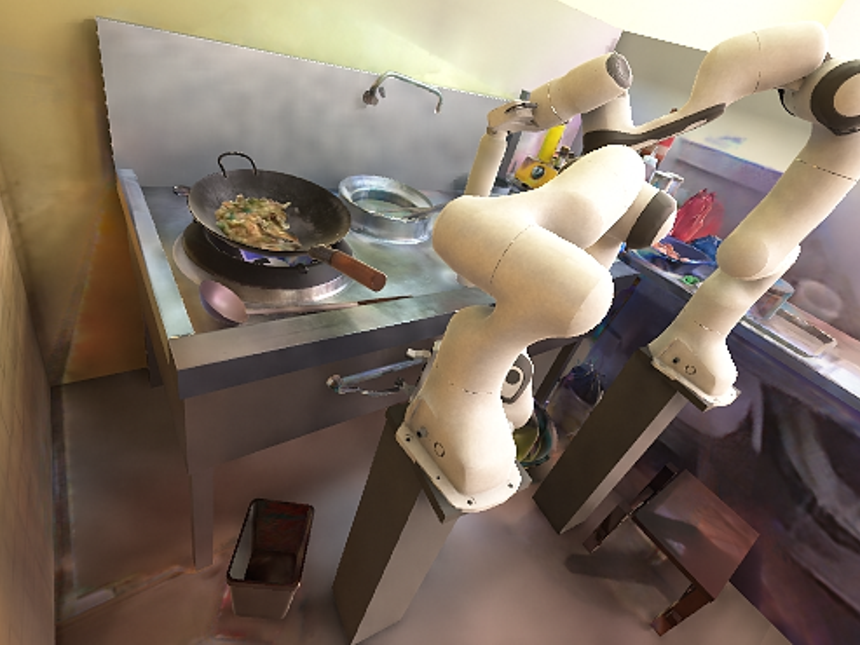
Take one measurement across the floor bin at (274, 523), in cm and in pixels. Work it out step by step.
Real size ≈ 16.4 cm
Edges: (234, 552), (303, 566)
Size in the image = √((303 − 234)² + (566 − 552)²) = 70 px
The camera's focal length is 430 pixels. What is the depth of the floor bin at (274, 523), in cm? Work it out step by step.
Distance from the camera = focal length × real size / size in the image = 430 × 16.4 / 70 = 100.7 cm
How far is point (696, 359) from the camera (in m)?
1.03
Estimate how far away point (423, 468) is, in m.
0.66
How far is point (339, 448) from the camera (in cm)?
148.6
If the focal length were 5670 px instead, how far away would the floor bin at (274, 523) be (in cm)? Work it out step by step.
Distance from the camera = focal length × real size / size in the image = 5670 × 16.4 / 70 = 1328.4 cm
